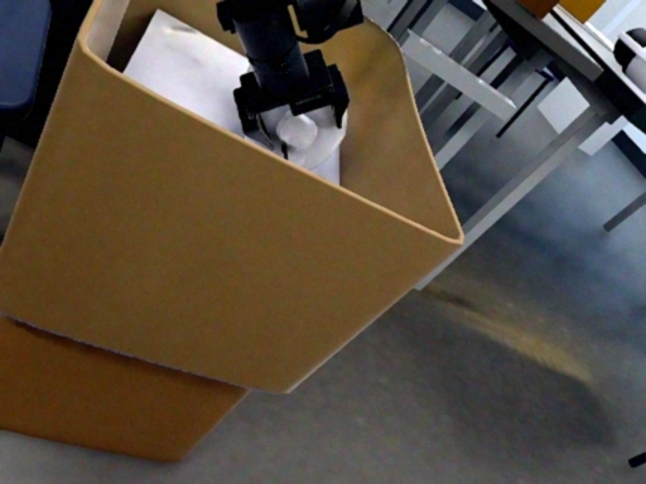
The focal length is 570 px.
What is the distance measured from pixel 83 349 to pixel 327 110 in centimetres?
42.3

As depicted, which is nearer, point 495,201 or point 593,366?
point 495,201

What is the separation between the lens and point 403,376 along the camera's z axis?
4.609 feet

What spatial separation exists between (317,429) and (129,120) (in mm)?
853

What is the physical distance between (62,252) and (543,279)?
7.168 ft

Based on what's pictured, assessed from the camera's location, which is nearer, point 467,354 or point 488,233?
point 467,354

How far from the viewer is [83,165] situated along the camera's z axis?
1.529 ft

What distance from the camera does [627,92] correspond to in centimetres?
124.1

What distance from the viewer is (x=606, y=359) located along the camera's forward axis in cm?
219.7

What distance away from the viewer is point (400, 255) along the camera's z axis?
22.07 inches

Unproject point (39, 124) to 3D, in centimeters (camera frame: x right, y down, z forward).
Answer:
(-57.9, -24.1, 115.7)

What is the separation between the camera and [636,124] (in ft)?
4.006

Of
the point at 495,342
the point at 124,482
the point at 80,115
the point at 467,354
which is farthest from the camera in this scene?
the point at 495,342

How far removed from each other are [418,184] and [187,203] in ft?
0.977

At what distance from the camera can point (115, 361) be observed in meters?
0.712

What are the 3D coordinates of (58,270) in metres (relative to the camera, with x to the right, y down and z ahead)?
(-0.256, 0.027, 0.547)

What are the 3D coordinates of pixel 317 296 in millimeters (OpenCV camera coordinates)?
(-6, 58, 596)

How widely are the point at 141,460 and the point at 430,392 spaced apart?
0.774 metres

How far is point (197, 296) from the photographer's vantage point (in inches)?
22.92

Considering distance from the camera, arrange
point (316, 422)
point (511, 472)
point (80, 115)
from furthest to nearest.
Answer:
point (511, 472) > point (316, 422) > point (80, 115)

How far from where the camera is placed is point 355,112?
0.952 meters

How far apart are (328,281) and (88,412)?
1.435ft

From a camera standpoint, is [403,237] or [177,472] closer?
[403,237]
